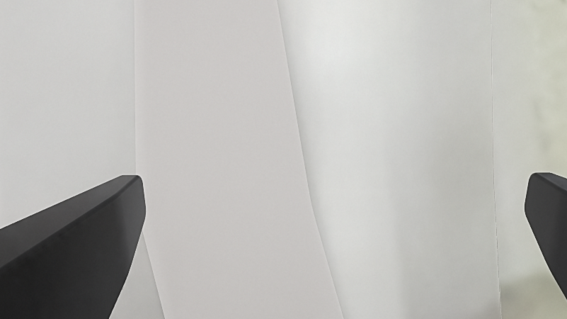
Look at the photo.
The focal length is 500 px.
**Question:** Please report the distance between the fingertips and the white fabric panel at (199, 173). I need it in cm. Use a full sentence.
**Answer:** The white fabric panel at (199, 173) lies roughly 11.5 cm from the fingertips.

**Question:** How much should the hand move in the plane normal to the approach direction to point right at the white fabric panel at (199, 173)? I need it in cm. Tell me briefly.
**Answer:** Move the gripper 5.2 cm left and 4.1 cm down.

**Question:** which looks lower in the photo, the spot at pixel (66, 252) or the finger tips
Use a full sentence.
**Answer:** In the photo, the spot at pixel (66, 252) appears lower than the finger tips.

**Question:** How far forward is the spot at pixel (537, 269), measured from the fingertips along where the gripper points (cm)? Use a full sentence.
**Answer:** Projected onto the approach axis, the distance from the fingertips to the spot at pixel (537, 269) comes to 7.6 cm.

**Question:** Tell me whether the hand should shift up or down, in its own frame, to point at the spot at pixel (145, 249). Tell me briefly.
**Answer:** It's down.

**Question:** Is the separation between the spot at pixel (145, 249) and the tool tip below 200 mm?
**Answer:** yes

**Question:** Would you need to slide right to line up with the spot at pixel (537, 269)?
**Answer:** yes

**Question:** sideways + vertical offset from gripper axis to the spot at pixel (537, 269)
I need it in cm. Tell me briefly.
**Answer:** Move the gripper 9.3 cm right and 8.0 cm down.

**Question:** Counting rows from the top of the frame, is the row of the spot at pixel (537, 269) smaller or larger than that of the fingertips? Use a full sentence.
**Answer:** The row number is larger for the spot at pixel (537, 269).

